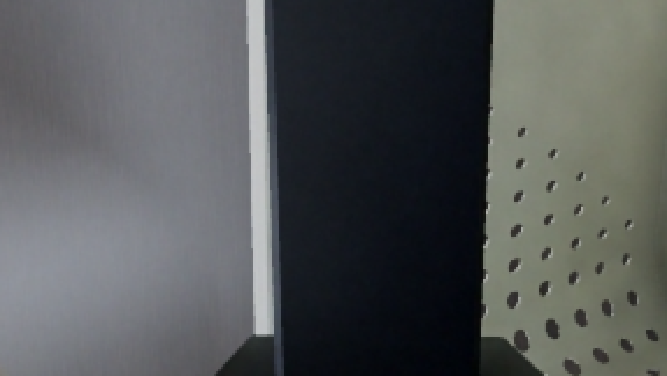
In camera coordinates, the spot at pixel x=654, y=295 has a depth of 436 millimetres.
The range from the camera to the spot at pixel x=470, y=179 is 98 millimetres.
Depth-wise, of the spot at pixel x=19, y=126 and the spot at pixel x=551, y=22, the nearer is the spot at pixel x=551, y=22.
In camera coordinates, the spot at pixel x=1, y=17 has a depth of 882 millimetres.
The distance from the camera to the spot at pixel x=586, y=258 is 422 millimetres.
The camera sees the spot at pixel x=489, y=319 at a depth of 408 millimetres.
